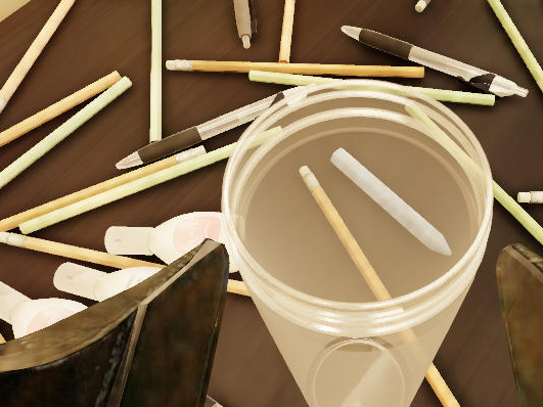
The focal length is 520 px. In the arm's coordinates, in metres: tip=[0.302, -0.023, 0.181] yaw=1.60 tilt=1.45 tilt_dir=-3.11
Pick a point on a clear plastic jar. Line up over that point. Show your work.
Clear plastic jar: at (381, 229)
Where the gripper would land: (360, 366)
Gap right in the picture: about 0.007 m
Gap up in the picture: about 0.017 m
Picture right, in the arm's axes = (cos(yaw), sin(yaw)) = (cos(1.60), sin(1.60)) = (-0.029, 1.000)
Picture up, in the arm's axes = (-sin(yaw), cos(yaw)) = (-1.000, -0.029)
Move = gap right * picture right + gap up * picture up = 0.007 * (-0.029, 1.000) + 0.017 * (-1.000, -0.029) = (-0.017, 0.007) m
New position = tip + move = (0.302, -0.023) + (-0.017, 0.007) = (0.285, -0.016) m
Length of the move = sqrt((-0.017)^2 + 0.007^2) = 0.018 m
Lined up before moving (within 0.02 m)? 0.018 < 0.02, so yes
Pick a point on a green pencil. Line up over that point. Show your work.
Green pencil: at (76, 121)
Where the gripper would land: (360, 366)
Gap right in the picture: about -0.195 m
Gap up in the picture: about 0.165 m
Picture right, in the arm's axes = (cos(yaw), sin(yaw)) = (cos(1.60), sin(1.60)) = (-0.029, 1.000)
Picture up, in the arm's axes = (-sin(yaw), cos(yaw)) = (-1.000, -0.029)
Move = gap right * picture right + gap up * picture up = -0.195 * (-0.029, 1.000) + 0.165 * (-1.000, -0.029) = (-0.159, -0.200) m
New position = tip + move = (0.302, -0.023) + (-0.159, -0.200) = (0.143, -0.223) m
Length of the move = sqrt((-0.159)^2 + (-0.200)^2) = 0.256 m
Lined up before moving (within 0.02 m)? 0.256 >= 0.02, so no
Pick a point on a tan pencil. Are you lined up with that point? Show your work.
Tan pencil: at (409, 74)
Where the gripper would land: (360, 366)
Gap right in the picture: about 0.034 m
Gap up in the picture: about 0.208 m
Picture right, in the arm's axes = (cos(yaw), sin(yaw)) = (cos(1.60), sin(1.60)) = (-0.029, 1.000)
Picture up, in the arm's axes = (-sin(yaw), cos(yaw)) = (-1.000, -0.029)
Move = gap right * picture right + gap up * picture up = 0.034 * (-0.029, 1.000) + 0.208 * (-1.000, -0.029) = (-0.209, 0.028) m
New position = tip + move = (0.302, -0.023) + (-0.209, 0.028) = (0.093, 0.005) m
Length of the move = sqrt((-0.209)^2 + 0.028^2) = 0.211 m
Lined up (within 0.02 m)? 0.211 >= 0.02, so no
